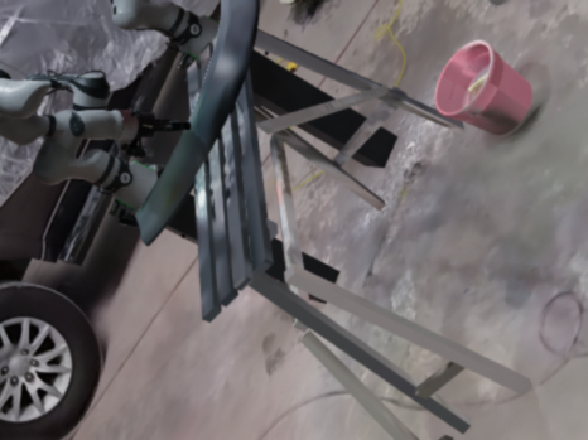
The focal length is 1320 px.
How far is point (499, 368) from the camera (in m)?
3.783
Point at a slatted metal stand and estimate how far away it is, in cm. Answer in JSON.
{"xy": [240, 138], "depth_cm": 383.4}
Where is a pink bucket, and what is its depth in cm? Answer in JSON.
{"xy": [507, 111], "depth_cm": 438.7}
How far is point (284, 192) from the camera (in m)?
4.354
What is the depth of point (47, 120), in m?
4.237
